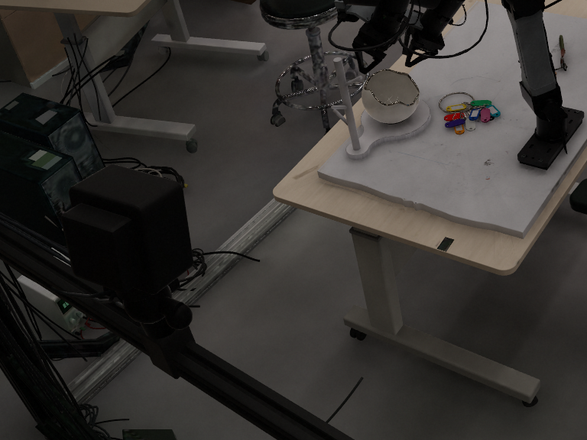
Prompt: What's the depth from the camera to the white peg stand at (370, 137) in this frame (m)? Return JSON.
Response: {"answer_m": 2.09}

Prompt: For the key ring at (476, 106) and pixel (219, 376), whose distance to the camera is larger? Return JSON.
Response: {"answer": "key ring at (476, 106)"}

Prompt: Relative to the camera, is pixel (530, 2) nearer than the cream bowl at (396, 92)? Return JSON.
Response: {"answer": true}

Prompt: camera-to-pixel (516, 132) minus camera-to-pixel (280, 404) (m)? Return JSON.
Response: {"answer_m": 0.89}

